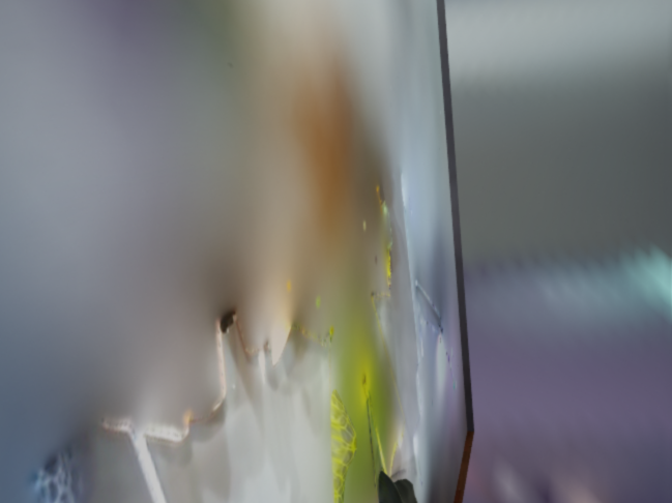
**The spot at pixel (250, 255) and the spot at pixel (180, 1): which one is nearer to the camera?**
The spot at pixel (180, 1)

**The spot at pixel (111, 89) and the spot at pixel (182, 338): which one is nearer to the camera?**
The spot at pixel (111, 89)

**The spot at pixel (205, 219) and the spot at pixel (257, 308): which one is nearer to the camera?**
The spot at pixel (205, 219)

